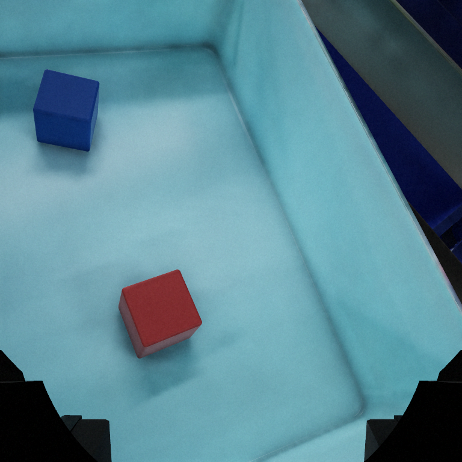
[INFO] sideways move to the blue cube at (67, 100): left 10.2 cm
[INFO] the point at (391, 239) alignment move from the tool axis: right 8.4 cm, then up 2.9 cm
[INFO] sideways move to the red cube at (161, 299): left 3.9 cm
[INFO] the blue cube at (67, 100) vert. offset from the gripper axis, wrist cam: up 10.4 cm
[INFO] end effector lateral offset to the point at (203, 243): left 2.0 cm
